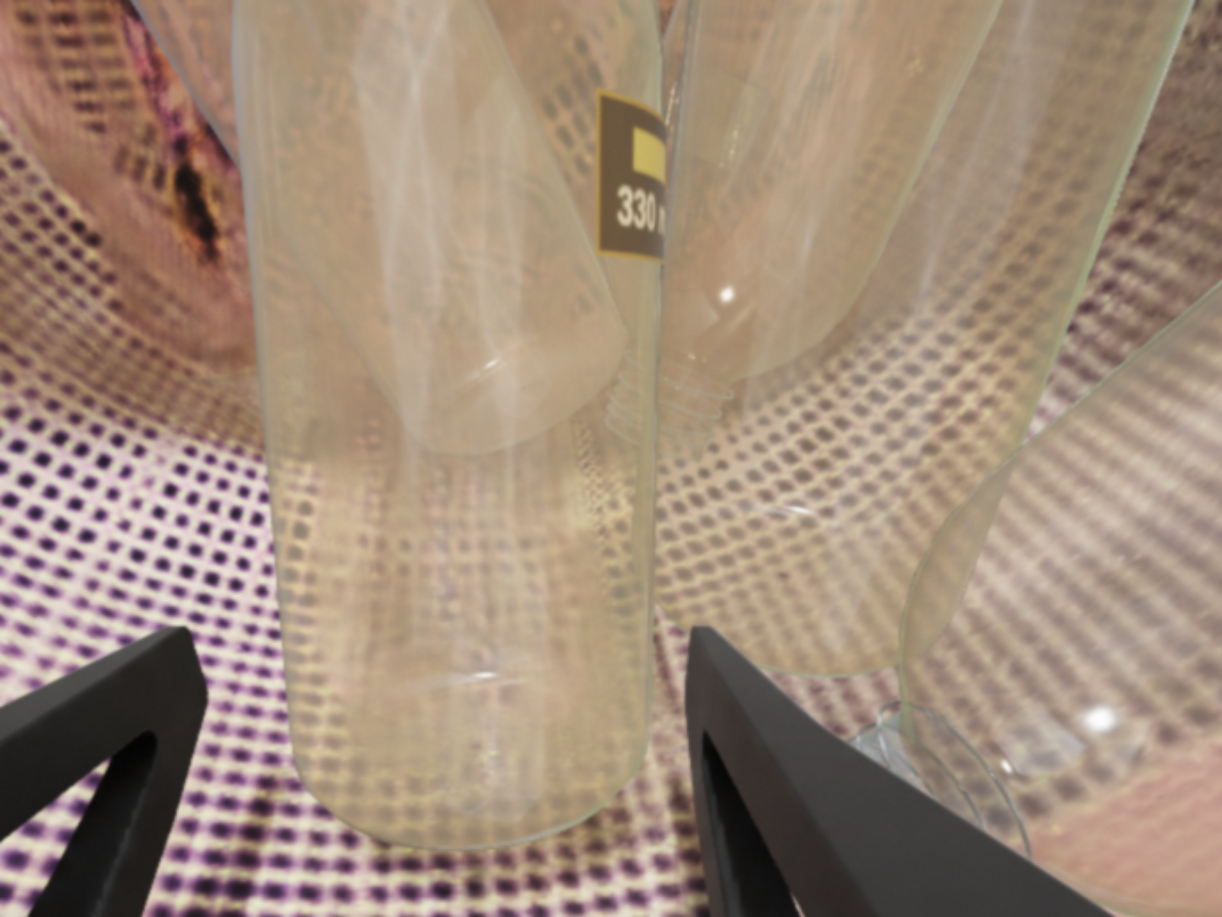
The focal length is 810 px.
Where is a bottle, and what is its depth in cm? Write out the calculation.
Pixel: (489, 537)
Opposite edges: (262, 421), (658, 421)
Apparent size = 658 - 262 = 396 px
Actual size: about 5.6 cm
Distance from the camera = focal length * actual size / apparent size = 810 * 5.6 / 396 = 11.5 cm
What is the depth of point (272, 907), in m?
0.14
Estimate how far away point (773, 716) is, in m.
0.08
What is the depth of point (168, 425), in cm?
19.6
